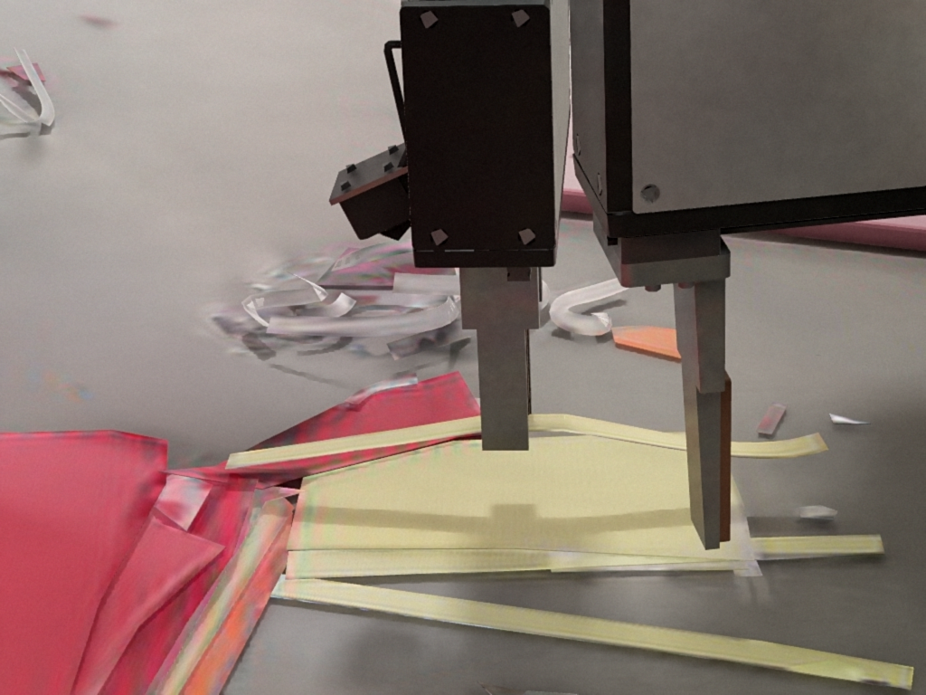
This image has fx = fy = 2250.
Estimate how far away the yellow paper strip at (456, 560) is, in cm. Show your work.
True span ≈ 12.3 cm
Endpoints: (286, 565), (651, 555)
Span in the image = sqrt((651 - 286)^2 + (565 - 555)^2) = 365 px
Depth = focal length * true span / span in the image = 2250 * 12.3 / 365 = 75.8 cm
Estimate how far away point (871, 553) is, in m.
0.752
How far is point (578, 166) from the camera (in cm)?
54.5
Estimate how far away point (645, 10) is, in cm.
49.4
